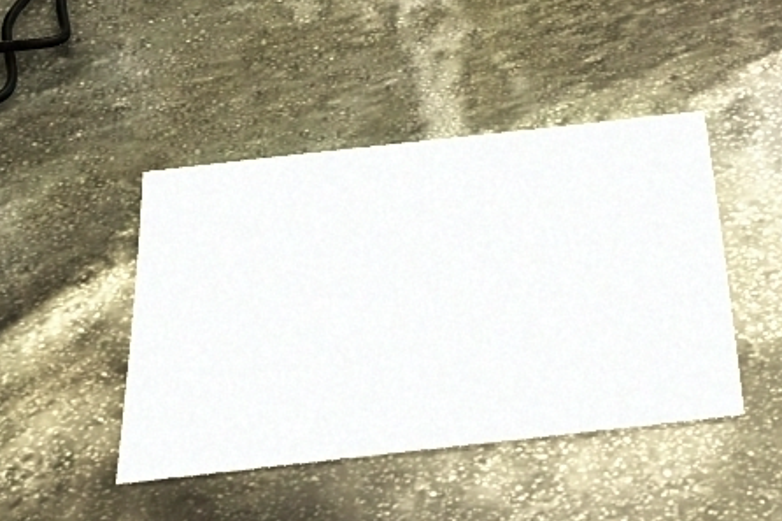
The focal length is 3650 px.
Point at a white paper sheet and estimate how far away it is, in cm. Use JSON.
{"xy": [255, 353], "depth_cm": 160.2}
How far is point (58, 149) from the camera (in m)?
1.74
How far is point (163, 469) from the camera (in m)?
1.55
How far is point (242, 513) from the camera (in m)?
1.52
